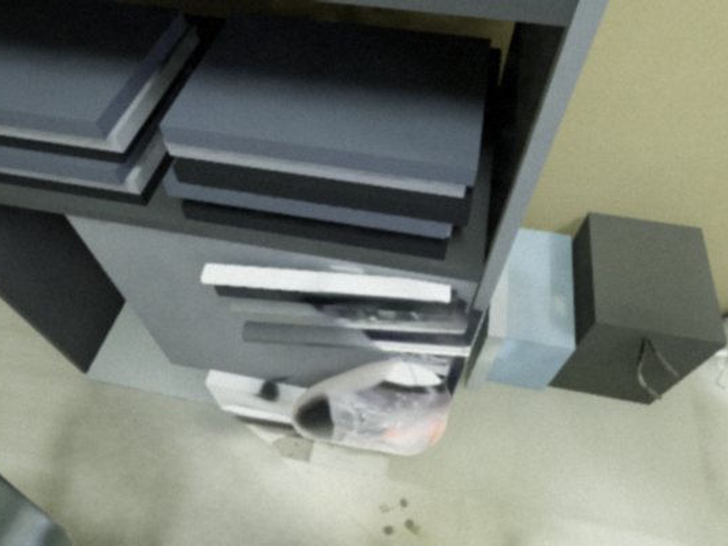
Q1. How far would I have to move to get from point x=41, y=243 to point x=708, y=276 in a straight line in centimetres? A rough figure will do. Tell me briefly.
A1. That's roughly 145 centimeters.

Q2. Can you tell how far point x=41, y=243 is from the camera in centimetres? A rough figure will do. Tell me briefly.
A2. Depth: 110 centimeters.

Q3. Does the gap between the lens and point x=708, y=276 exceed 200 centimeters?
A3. no

